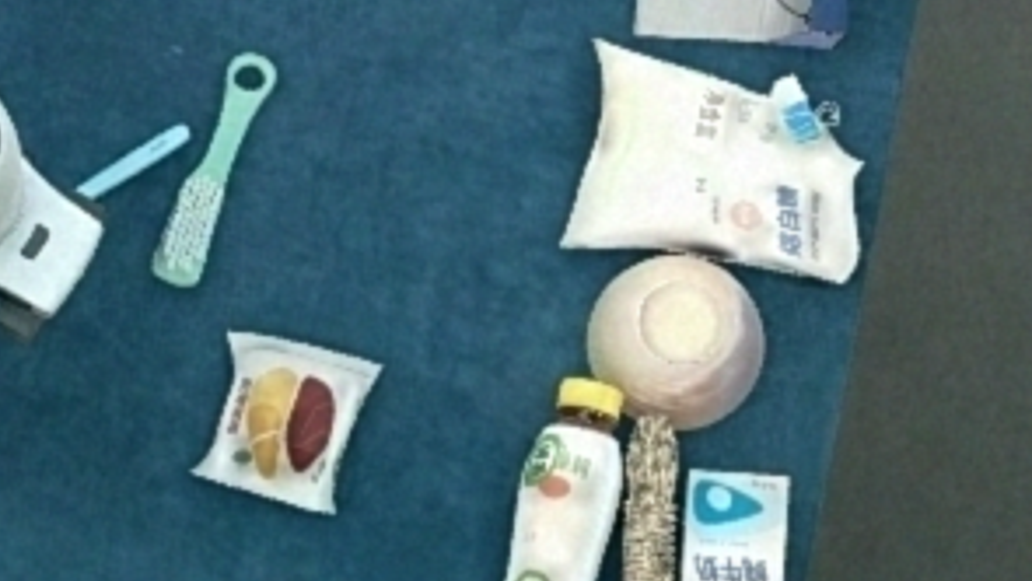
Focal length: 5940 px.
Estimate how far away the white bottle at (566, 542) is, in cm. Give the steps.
Actual span ≈ 5.8 cm
Edges: (514, 531), (604, 550)
Apparent span = √((604 - 514)² + (550 - 531)²) = 92 px
Distance from the camera = focal length × actual span / apparent span = 5940 × 5.8 / 92 = 374.5 cm
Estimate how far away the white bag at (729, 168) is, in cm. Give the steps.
Actual span ≈ 17.1 cm
Edges: (595, 145), (852, 189)
Apparent span = √((852 - 595)² + (189 - 145)²) = 261 px
Distance from the camera = focal length × actual span / apparent span = 5940 × 17.1 / 261 = 389.2 cm
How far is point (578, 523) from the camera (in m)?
3.781
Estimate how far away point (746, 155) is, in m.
3.878
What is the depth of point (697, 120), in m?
3.886
